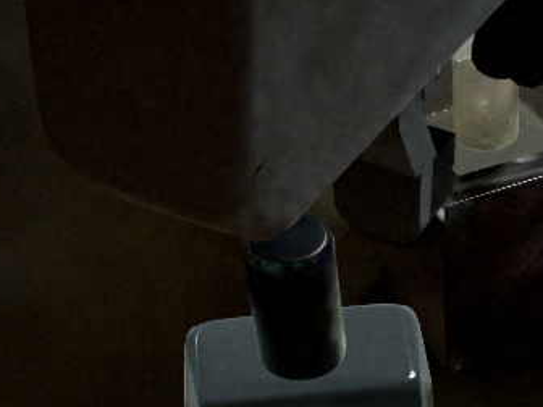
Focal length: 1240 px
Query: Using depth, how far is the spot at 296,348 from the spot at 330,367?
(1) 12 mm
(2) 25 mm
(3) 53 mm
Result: 1
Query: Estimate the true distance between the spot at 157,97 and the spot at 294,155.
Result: 20 mm.
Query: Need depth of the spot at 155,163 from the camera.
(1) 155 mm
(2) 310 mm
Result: 1
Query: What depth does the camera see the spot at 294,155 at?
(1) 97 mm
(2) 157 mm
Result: 2
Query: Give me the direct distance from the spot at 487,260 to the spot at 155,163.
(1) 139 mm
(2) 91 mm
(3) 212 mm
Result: 3
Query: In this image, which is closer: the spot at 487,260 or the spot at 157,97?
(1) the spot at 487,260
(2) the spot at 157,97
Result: 2
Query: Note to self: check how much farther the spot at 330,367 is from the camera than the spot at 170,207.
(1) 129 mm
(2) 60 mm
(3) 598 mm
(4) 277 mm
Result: 1
